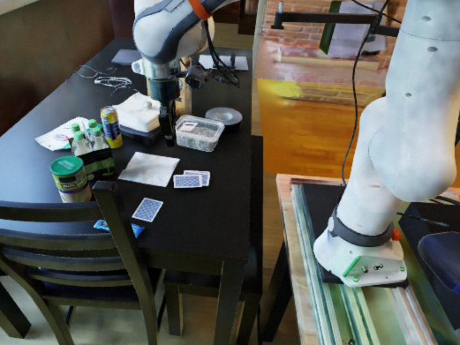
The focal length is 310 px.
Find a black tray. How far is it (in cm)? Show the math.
Position in the image: (153, 135)
Opposite edges: (123, 134), (158, 136)
Size in pixels = √((158 - 123)² + (136 - 134)²) = 35 px
Actual size ≈ 13.6 cm
Distance from the camera = focal length · actual size / size in pixels = 310 · 13.6 / 35 = 120.5 cm
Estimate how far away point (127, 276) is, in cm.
92.8
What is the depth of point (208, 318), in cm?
145.9
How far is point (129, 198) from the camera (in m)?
0.969
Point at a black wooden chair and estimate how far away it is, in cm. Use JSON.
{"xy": [55, 287], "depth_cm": 104.8}
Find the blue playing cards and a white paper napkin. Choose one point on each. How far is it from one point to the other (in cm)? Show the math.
Blue playing cards: pixel (178, 179), depth ≈ 103.2 cm
White paper napkin: pixel (142, 171), depth ≈ 106.3 cm
Gap across the image ≈ 13.1 cm
Depth gap = 106.3 - 103.2 = 3.1 cm
Distance = √(gap across the image² + depth gap²) = √(13.1² + 3.1²) = 13.5 cm
